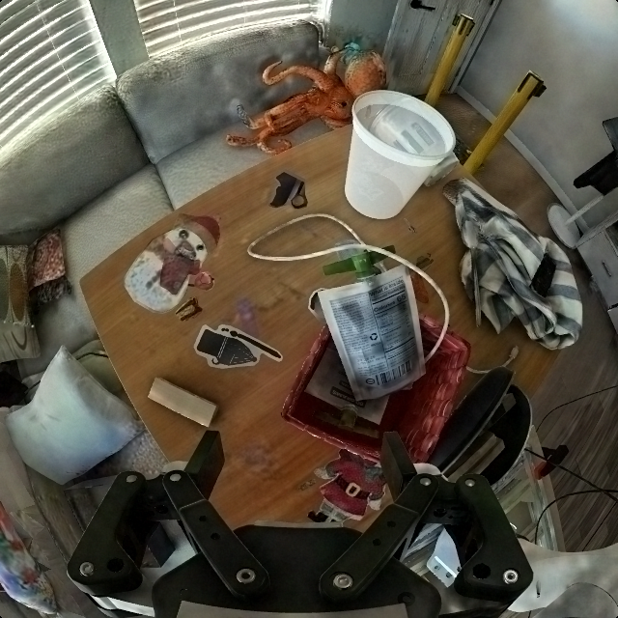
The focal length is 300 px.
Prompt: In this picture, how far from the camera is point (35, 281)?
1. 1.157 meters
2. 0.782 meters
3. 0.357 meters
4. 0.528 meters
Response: 2. 0.782 meters

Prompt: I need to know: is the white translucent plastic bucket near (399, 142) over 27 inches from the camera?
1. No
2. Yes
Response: 1. No

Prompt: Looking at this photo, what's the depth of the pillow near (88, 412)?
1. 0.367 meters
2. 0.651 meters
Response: 2. 0.651 meters

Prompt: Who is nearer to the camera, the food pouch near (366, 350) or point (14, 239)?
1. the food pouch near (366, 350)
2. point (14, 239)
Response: 1. the food pouch near (366, 350)

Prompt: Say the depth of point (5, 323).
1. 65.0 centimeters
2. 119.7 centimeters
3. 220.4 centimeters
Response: 1. 65.0 centimeters

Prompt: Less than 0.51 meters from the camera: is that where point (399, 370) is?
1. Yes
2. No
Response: 1. Yes

